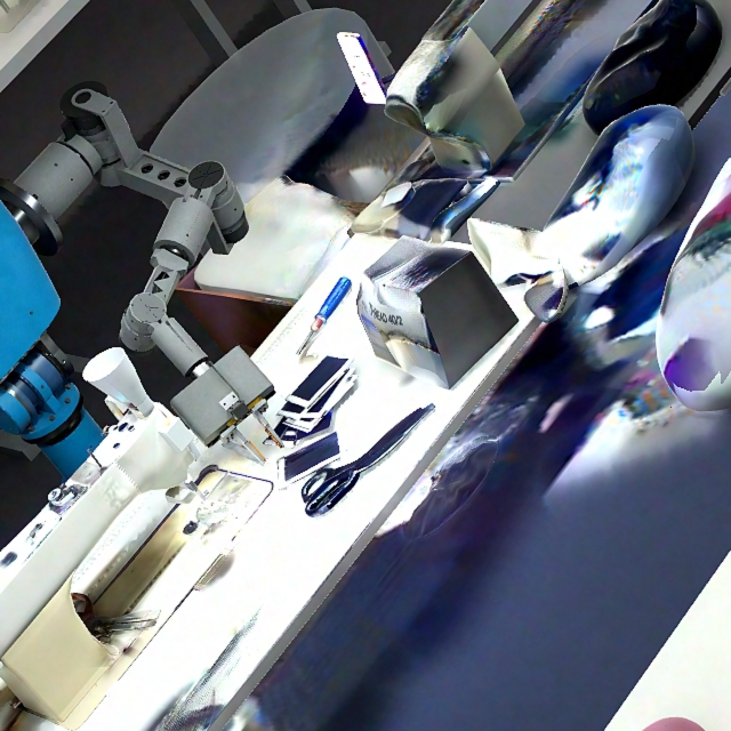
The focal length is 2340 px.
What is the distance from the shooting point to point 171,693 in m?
3.29

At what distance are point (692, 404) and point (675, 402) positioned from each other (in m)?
0.06

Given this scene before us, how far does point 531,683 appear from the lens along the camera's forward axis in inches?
115.99

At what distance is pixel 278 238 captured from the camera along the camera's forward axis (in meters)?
4.44

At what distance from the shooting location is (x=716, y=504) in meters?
3.01

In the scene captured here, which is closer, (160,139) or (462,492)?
(462,492)

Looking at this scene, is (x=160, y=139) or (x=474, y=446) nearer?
(x=474, y=446)

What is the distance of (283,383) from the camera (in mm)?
3731

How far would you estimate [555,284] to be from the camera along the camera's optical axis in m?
3.50

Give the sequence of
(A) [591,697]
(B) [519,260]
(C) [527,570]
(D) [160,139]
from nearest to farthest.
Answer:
1. (A) [591,697]
2. (C) [527,570]
3. (B) [519,260]
4. (D) [160,139]

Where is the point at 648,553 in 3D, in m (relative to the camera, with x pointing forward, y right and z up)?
(3.011, 0.363, -0.241)

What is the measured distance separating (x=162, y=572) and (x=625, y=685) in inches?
35.83

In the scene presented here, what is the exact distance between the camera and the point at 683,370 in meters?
3.14

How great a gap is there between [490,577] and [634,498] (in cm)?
22.0

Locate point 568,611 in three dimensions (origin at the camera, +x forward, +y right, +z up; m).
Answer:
(3.009, 0.260, -0.316)

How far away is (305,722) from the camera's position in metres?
3.12

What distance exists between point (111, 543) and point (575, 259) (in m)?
0.84
